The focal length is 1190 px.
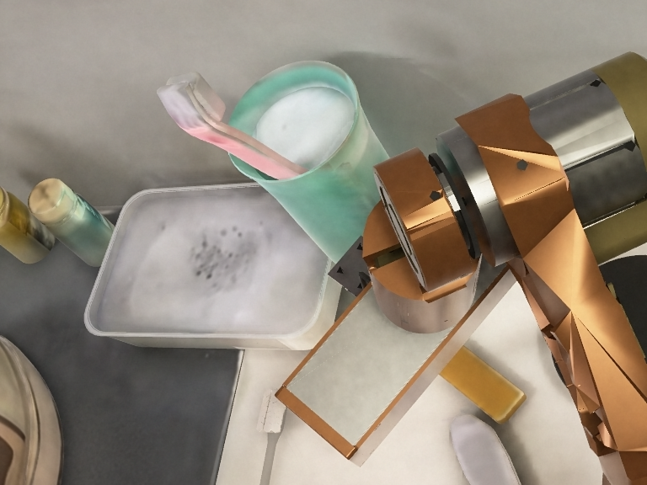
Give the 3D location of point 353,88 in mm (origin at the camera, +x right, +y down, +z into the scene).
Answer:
(16, -82, 638)

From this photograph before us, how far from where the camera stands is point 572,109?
0.38m

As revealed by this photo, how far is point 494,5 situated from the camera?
608 mm

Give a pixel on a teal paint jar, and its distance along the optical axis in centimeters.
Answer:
(82,229), 85.2 centimeters

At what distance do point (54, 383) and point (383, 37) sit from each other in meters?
0.37

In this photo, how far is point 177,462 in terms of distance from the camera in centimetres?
77.7

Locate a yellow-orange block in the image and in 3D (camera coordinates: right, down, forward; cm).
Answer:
(504, 405), at (10.6, 9.6, 69.9)

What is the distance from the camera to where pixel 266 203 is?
0.81 m

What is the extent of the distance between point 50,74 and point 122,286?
6.18 inches

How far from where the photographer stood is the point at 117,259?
839mm

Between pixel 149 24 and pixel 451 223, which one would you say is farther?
pixel 149 24

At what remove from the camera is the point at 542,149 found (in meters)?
0.37

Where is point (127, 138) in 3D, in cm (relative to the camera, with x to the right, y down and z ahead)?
(-13.4, -7.1, 81.6)

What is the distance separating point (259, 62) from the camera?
2.294ft

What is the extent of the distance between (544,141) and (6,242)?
60.0 centimetres

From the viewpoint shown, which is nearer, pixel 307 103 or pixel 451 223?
pixel 451 223

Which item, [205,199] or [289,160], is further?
[205,199]

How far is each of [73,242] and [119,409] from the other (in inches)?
5.05

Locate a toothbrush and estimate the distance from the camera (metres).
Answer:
(268, 419), 0.748 metres

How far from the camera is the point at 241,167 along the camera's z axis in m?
0.64
